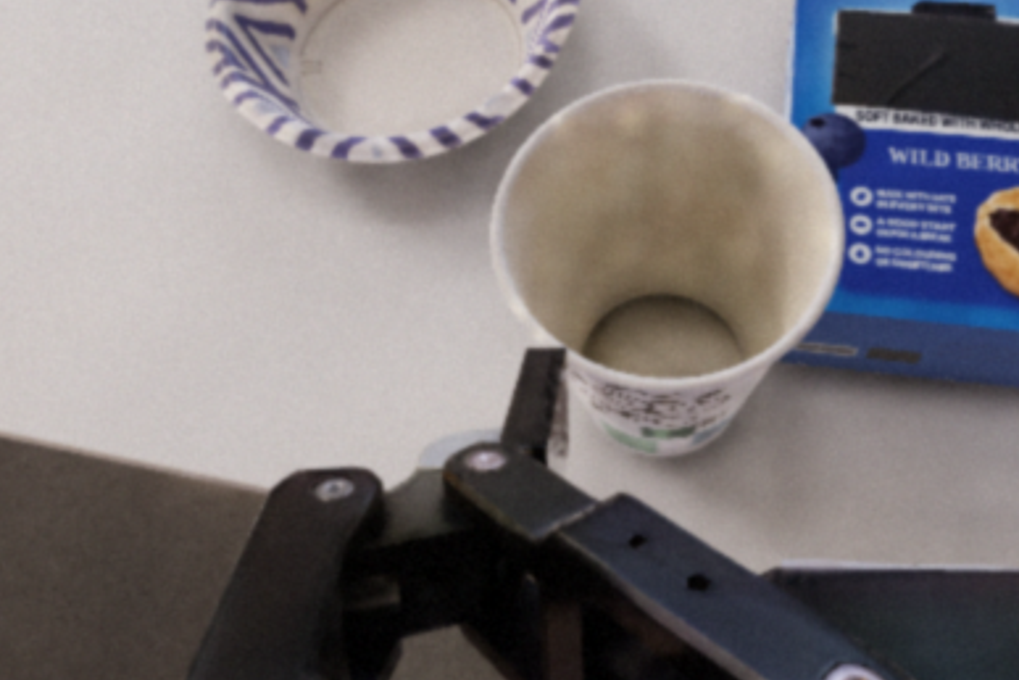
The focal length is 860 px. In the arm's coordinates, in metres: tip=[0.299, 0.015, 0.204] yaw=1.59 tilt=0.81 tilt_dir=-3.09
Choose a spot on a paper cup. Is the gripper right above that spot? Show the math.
Paper cup: pixel (720, 225)
Where the gripper would land: (726, 510)
Error right in the picture ≈ -0.003 m
Error up in the picture ≈ 0.080 m
Picture right, in the arm's axes = (cos(yaw), sin(yaw)) = (cos(1.59), sin(1.59)) = (-0.019, 1.000)
Picture up, in the arm's axes = (-sin(yaw), cos(yaw)) = (-1.000, -0.019)
Move = error right · picture right + error up · picture up = -0.003 · (-0.019, 1.000) + 0.080 · (-1.000, -0.019) = (-0.080, -0.005) m
Goal = tip + move = (0.299, 0.015) + (-0.080, -0.005) = (0.219, 0.010) m
Distance to move = √((-0.080)² + (-0.005)²) = 0.080 m
Lined up (within 0.02 m)? 0.080 ≥ 0.02, so no
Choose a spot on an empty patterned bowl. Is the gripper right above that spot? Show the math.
Empty patterned bowl: pixel (451, 3)
Where the gripper would land: (726, 510)
Error right in the picture ≈ -0.116 m
Error up in the picture ≈ 0.232 m
Picture right, in the arm's axes = (cos(yaw), sin(yaw)) = (cos(1.59), sin(1.59)) = (-0.019, 1.000)
Picture up, in the arm's axes = (-sin(yaw), cos(yaw)) = (-1.000, -0.019)
Move = error right · picture right + error up · picture up = -0.116 · (-0.019, 1.000) + 0.232 · (-1.000, -0.019) = (-0.230, -0.120) m
Goal = tip + move = (0.299, 0.015) + (-0.230, -0.120) = (0.069, -0.105) m
Distance to move = √((-0.230)² + (-0.120)²) = 0.259 m
Lined up (within 0.02 m)? 0.259 ≥ 0.02, so no
